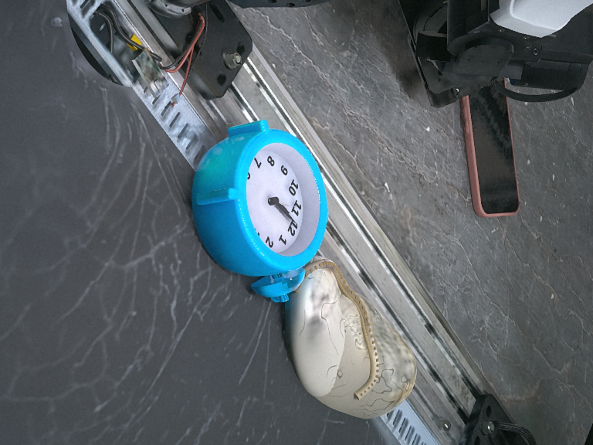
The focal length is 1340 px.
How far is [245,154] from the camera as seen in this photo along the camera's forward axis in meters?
0.948

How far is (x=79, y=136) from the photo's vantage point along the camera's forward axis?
891mm

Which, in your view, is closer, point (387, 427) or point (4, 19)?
point (4, 19)

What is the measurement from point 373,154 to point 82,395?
15.61 inches

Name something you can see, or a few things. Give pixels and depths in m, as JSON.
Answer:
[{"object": "black phone", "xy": [493, 110], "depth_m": 1.303}, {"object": "blue alarm clock", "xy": [235, 184], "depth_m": 0.938}, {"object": "pink phone case", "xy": [470, 170], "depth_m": 1.269}]

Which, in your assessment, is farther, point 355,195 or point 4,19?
point 355,195

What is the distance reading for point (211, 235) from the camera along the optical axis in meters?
0.956

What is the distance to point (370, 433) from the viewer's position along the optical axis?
1.097 metres

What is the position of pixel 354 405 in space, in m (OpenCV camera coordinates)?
(0.046, 0.147, 1.069)

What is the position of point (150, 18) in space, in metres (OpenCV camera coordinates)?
(-0.105, -0.145, 0.952)

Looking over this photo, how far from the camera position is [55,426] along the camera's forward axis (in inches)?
33.23

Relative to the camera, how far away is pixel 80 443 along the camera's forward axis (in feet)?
2.815

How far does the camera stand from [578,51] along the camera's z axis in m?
1.034

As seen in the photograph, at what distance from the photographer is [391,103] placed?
46.76 inches

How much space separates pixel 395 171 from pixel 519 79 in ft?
0.532

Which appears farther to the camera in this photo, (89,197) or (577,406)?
(577,406)

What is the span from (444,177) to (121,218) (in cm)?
41.9

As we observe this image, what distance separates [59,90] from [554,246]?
668 millimetres
